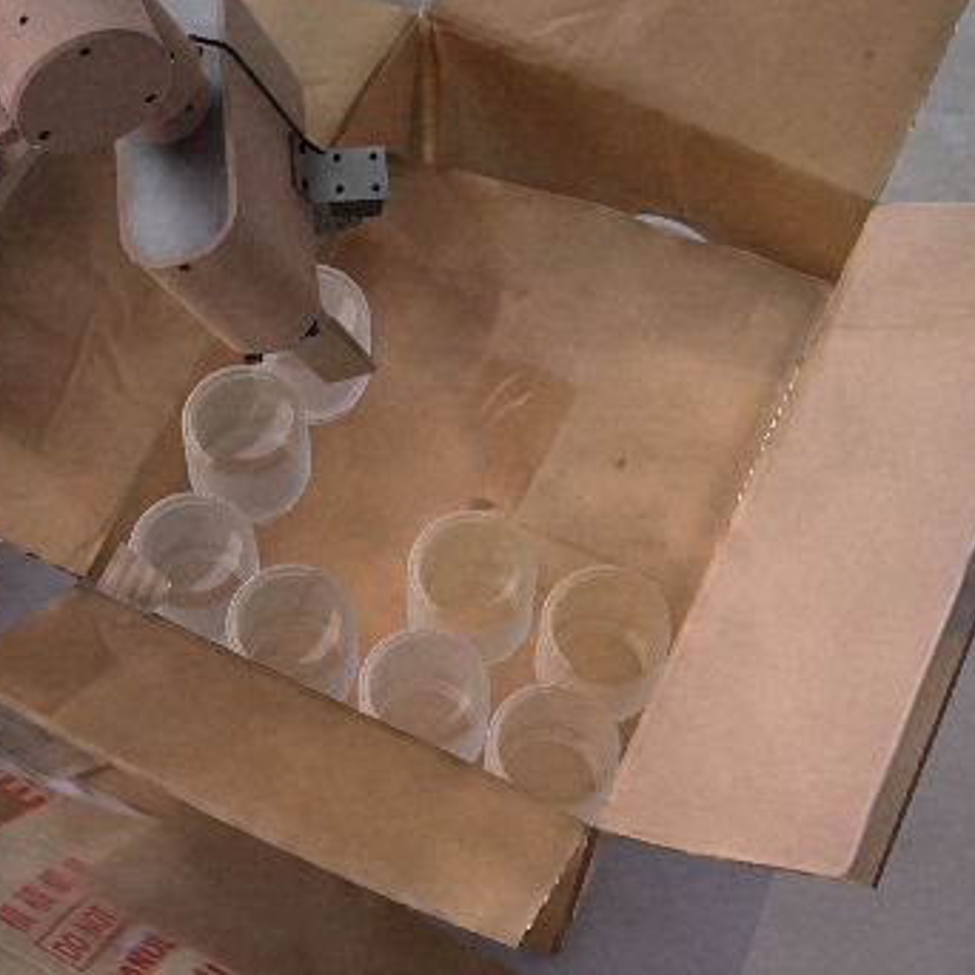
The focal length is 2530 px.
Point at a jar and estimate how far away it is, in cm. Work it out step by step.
Position in the image: (238, 437)
Edges: (185, 444), (310, 444)
Span in the image = 310 − 185 = 125 px
Real span ≈ 6.0 cm
Distance from the camera = focal length × real span / span in the image = 2530 × 6.0 / 125 = 121.4 cm
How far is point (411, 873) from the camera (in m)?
1.01
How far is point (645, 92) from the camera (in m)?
1.27
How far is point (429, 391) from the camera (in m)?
1.28
